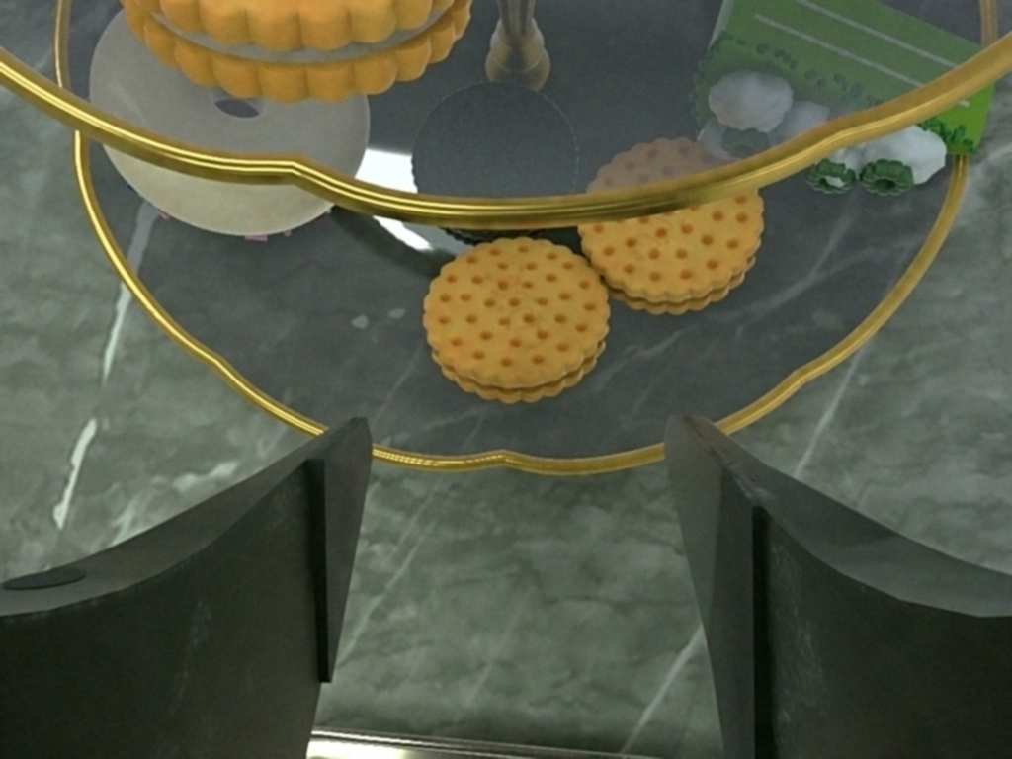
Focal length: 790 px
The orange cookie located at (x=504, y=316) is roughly 4.7 centimeters across.
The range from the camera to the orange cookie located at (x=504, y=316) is 19.9 centimeters.
